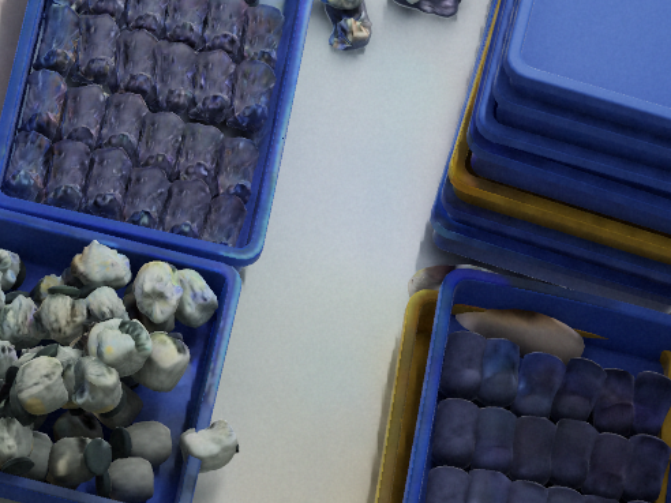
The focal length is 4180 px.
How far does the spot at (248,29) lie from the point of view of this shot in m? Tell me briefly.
3.80 meters from the camera.
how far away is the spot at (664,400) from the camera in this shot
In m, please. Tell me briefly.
Approximately 3.65 meters.
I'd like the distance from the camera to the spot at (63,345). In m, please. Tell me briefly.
Around 3.66 meters.
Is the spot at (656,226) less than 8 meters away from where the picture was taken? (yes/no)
Yes
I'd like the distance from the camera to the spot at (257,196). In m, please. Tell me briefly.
Depth: 3.73 meters.
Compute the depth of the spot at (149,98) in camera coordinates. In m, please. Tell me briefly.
3.77 meters or so.
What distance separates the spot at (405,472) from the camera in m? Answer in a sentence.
Its depth is about 3.66 meters.
